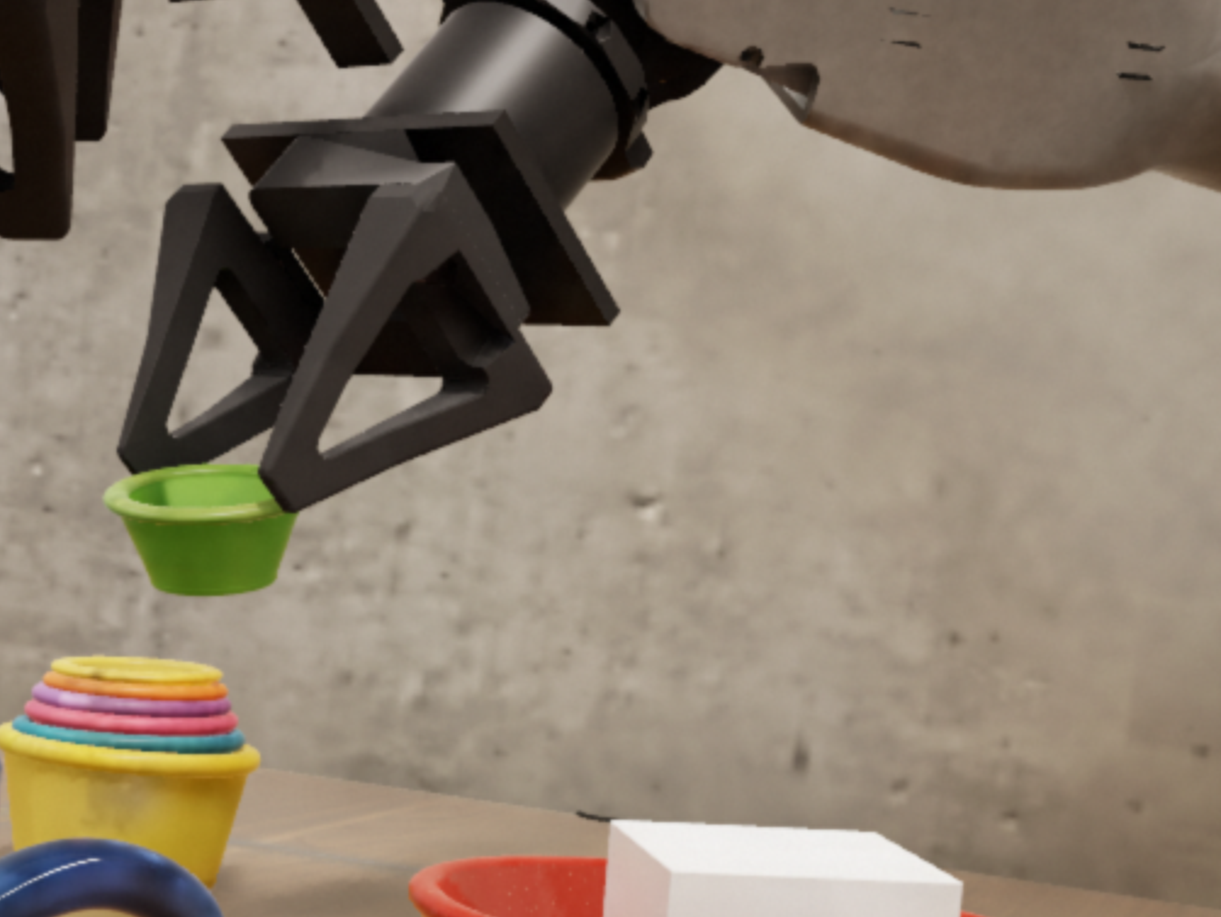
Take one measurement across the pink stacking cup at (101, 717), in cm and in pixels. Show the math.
Physical span ≈ 6.7 cm
Endpoints: (26, 712), (235, 728)
Span in pixels = √((235 − 26)² + (728 − 712)²) = 210 px
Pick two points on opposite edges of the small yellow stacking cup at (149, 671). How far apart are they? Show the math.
Physical span ≈ 5.5 cm
Endpoints: (51, 664), (220, 677)
Span in pixels = √((220 − 51)² + (677 − 664)²) = 169 px
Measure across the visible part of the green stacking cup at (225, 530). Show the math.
Physical span ≈ 4.0 cm
Endpoints: (126, 530), (291, 530)
Span in pixels = 291 − 126 = 165 px
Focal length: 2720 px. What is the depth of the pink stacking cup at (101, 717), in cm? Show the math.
Depth = focal length × physical span ÷ span in pixels = 2720 × 6.7 ÷ 210 = 86.8 cm
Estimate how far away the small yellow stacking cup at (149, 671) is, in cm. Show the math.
Depth = focal length × physical span ÷ span in pixels = 2720 × 5.5 ÷ 169 = 88.5 cm
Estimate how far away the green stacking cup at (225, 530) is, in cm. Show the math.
Depth = focal length × physical span ÷ span in pixels = 2720 × 4.0 ÷ 165 = 65.9 cm
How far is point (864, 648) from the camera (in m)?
1.183
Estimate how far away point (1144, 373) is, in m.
1.144
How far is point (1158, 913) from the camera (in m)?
1.111
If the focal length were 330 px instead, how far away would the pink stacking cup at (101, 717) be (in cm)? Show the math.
Depth = focal length × physical span ÷ span in pixels = 330 × 6.7 ÷ 210 = 10.5 cm
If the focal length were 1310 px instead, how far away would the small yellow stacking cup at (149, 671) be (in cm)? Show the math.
Depth = focal length × physical span ÷ span in pixels = 1310 × 5.5 ÷ 169 = 42.6 cm
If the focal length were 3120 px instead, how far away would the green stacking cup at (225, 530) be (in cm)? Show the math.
Depth = focal length × physical span ÷ span in pixels = 3120 × 4.0 ÷ 165 = 75.6 cm
